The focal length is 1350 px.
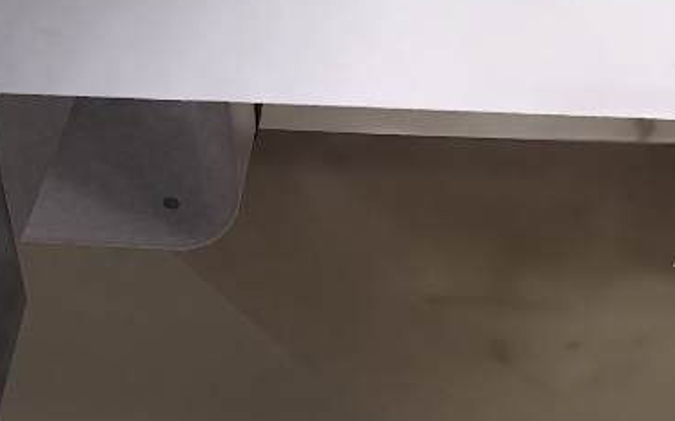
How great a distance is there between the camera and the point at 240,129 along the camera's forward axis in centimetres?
95.8

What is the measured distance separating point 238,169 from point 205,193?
3.2 cm

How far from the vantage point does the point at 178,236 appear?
3.195ft

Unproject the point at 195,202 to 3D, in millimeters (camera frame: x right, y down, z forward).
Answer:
(-100, -6, 949)

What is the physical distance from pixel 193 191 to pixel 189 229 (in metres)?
0.04

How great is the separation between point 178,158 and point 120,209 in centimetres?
7.0

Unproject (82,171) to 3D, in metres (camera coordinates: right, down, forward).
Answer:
(-0.178, -0.027, 0.939)

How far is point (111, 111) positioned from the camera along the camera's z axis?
89.8 centimetres

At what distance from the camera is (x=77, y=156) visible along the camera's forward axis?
0.93 metres

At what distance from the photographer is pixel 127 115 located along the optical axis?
899mm

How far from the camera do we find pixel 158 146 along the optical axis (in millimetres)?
915

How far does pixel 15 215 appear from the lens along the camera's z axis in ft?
2.43

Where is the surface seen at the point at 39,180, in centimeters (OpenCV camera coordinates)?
(-17.3, -1.7, 77.9)

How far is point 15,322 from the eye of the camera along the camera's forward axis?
0.09 m

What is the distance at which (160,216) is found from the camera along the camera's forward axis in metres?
0.96

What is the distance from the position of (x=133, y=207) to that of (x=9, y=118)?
0.798 ft
